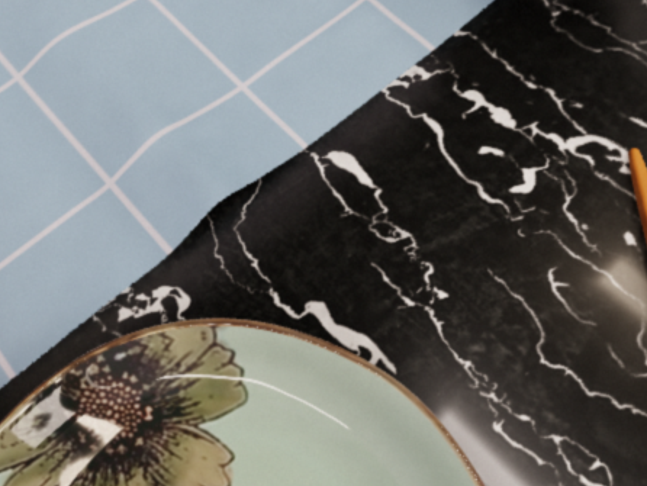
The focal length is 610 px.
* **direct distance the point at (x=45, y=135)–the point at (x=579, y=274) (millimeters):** 250
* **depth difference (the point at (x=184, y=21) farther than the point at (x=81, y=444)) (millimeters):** 92
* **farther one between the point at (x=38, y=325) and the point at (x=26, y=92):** point at (x=26, y=92)
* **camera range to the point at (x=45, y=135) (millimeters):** 286
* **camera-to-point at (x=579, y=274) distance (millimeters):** 266
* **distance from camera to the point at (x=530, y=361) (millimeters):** 251
